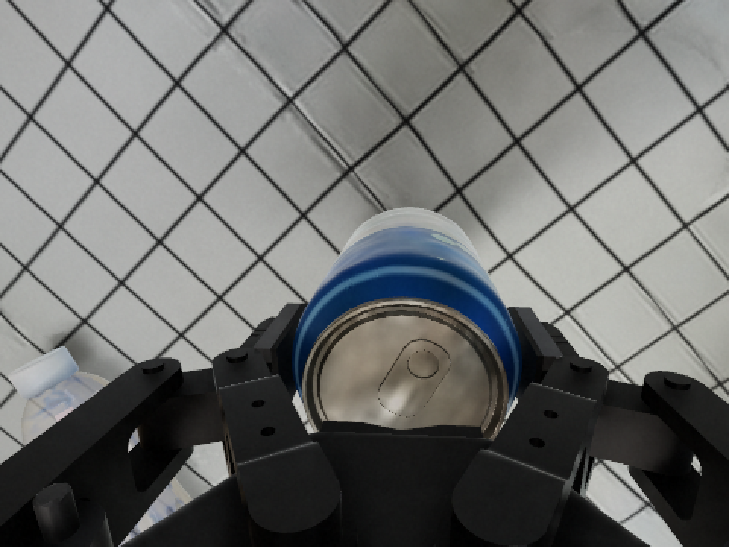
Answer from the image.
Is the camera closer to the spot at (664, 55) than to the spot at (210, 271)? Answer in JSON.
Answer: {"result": true}
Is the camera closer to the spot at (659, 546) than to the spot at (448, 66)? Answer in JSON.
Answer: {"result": false}
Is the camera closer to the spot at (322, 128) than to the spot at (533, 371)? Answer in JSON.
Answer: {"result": false}
